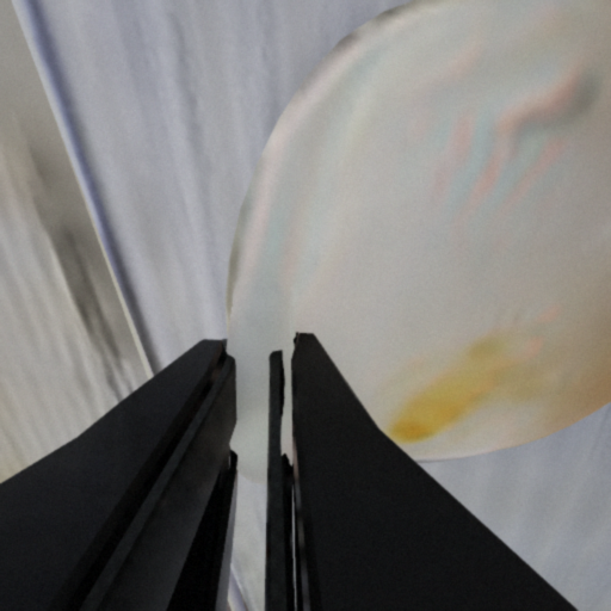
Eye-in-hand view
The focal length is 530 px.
Prompt: Depth to the spot at (417, 50), please. Use cm. Reply in plain English.
Response: By my estimate, the spot at (417, 50) is 7.7 cm from the camera.

Prompt: How far is the spot at (333, 288) located from the spot at (23, 50)? Use cm. Reply in plain English.
Response: Measured in 3D, the distance from the spot at (333, 288) to the spot at (23, 50) is 24.3 cm.

Prompt: Measure the straight-line distance from the spot at (500, 507) to the spot at (162, 93). Use cm. Reply in plain English.
Response: The spot at (162, 93) lies at a distance from the spot at (500, 507) of about 15.1 cm.

Prompt: camera to the spot at (500, 507) distance pls
Use cm. Reply in plain English.
Response: The picture puts the spot at (500, 507) at a depth of 16.5 cm.

Prompt: Estimate the distance from the camera to the spot at (307, 350). Use cm. Reply in plain English.
Response: The distance between the lens and the spot at (307, 350) is 7.0 cm.

Prompt: For this image, is the camera closer to the spot at (162, 93) or not, when compared with the spot at (23, 50)? Answer yes or no.
Response: yes

Prompt: Where along the depth axis is the spot at (128, 470), counting from the camera? Use cm. Reply in plain English.
Response: From the viewpoint of this photo, the spot at (128, 470) is 4.1 cm away.

Prompt: How far away does the spot at (333, 288) sit from the point where this was shot? Use cm. Reply in plain English.
Response: The range from the camera to the spot at (333, 288) is 8.3 cm.

